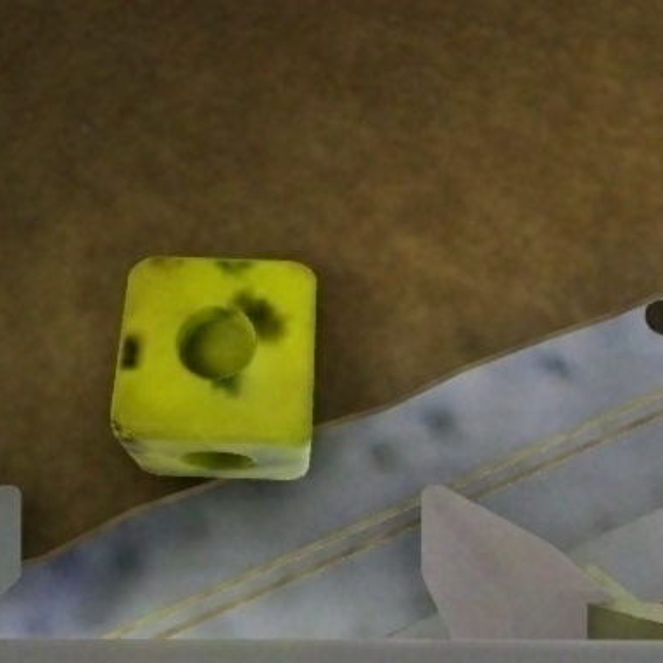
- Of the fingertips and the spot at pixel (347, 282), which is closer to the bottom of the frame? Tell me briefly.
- The fingertips are nearer the bottom of the frame than the spot at pixel (347, 282).
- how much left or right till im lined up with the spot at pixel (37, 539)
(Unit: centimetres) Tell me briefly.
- Best guess: 4.0 cm to the left.
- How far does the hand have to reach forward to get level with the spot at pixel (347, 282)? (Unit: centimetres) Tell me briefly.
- 3.4 cm ahead.
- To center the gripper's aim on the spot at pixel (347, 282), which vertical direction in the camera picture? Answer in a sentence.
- I'd say up.
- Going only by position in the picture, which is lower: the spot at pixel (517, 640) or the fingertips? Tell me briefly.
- In the picture, the spot at pixel (517, 640) appears lower than the fingertips.
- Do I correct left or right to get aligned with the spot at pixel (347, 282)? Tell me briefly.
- Looks like right.
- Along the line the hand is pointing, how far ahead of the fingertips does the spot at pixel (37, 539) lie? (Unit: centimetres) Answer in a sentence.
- It's 1.0 cm.
